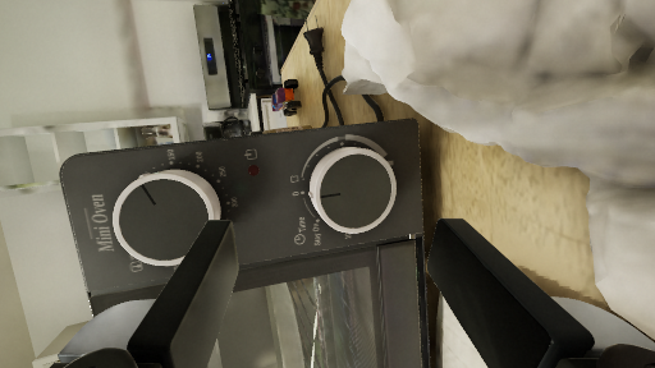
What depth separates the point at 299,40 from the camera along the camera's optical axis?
0.378 metres

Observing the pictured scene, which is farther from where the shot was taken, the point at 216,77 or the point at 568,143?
the point at 216,77

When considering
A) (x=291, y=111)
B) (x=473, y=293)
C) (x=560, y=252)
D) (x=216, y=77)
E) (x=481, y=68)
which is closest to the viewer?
(x=473, y=293)

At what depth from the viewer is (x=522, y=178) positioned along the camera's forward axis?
0.120m

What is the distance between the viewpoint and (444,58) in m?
0.087

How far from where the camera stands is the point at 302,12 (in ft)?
3.891

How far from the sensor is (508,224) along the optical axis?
0.427ft

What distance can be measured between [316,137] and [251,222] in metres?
0.058

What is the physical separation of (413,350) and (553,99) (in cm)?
15.7

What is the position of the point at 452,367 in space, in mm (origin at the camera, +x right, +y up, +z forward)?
(76, -115, 171)

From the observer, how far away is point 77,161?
9.8cm

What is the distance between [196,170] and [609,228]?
0.159 meters

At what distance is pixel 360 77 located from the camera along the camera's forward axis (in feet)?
0.462

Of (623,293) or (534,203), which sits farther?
(534,203)

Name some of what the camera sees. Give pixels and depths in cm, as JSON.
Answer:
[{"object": "toy monster truck", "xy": [292, 106], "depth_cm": 41.0}, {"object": "black power cord", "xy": [314, 33], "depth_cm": 27.7}]

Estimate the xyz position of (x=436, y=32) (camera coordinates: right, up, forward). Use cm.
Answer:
(3.6, 5.3, 8.3)

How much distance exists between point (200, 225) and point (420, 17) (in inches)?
4.67

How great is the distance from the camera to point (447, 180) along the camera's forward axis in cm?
15.9
